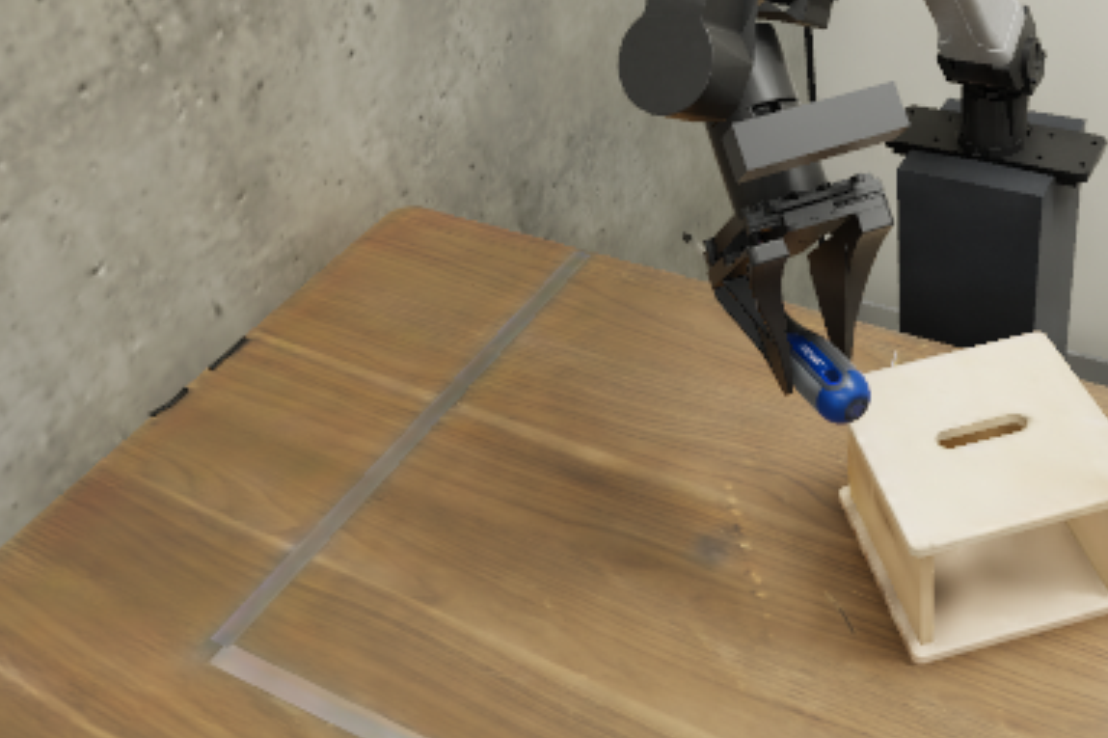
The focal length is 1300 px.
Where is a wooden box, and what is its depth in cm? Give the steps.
Location: (999, 461)
Edge pixels: (958, 350), (1034, 633)
Apparent size = sqrt((1034 - 958)**2 + (633 - 350)**2) = 293 px
Real size ~ 18.4 cm
Distance from the camera = focal length * real size / apparent size = 1300 * 18.4 / 293 = 81.6 cm
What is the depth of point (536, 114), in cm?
147.0
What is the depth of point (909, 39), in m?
1.941
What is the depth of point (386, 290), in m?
1.191
